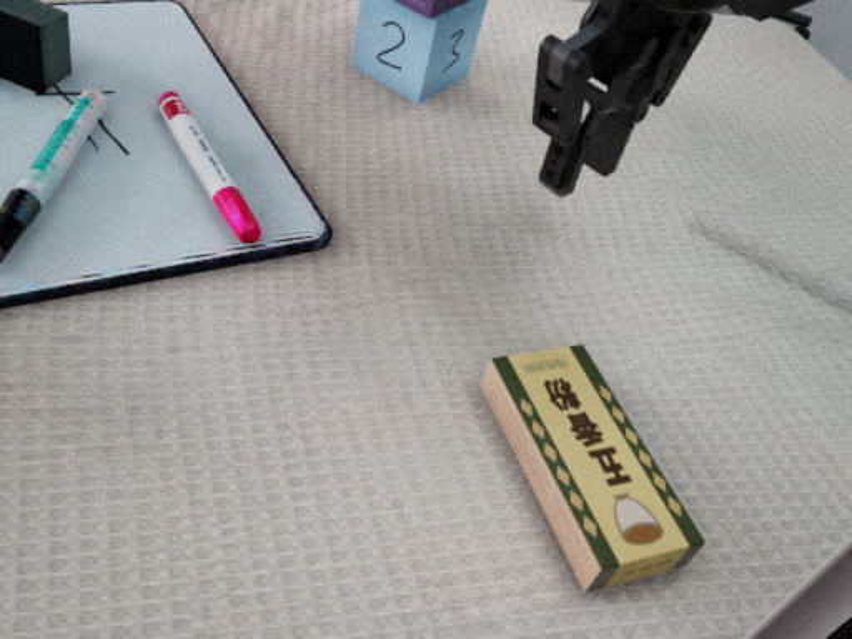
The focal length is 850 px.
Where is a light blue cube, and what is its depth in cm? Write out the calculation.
Location: (391, 49)
Opposite edges: (352, 52), (474, 52)
Span in the image = 474 − 352 = 122 px
Real span ≈ 9.7 cm
Depth = focal length × real span ÷ span in the image = 850 × 9.7 ÷ 122 = 67.6 cm
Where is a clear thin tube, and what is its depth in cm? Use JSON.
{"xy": [819, 280], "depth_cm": 58.4}
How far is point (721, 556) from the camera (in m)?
0.419
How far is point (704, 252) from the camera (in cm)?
59.7
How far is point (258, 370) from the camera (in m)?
0.439
